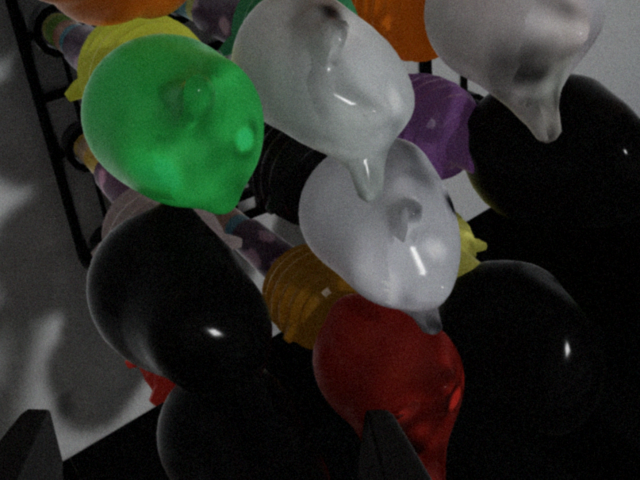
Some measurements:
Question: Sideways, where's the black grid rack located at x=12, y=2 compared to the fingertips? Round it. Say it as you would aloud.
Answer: left six centimetres

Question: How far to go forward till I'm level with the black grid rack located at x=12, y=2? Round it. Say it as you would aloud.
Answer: fourteen centimetres

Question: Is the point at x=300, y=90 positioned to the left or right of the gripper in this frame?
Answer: right

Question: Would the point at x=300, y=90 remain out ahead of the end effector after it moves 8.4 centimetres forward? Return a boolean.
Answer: false

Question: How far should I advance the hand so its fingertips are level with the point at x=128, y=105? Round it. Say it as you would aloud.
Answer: five centimetres

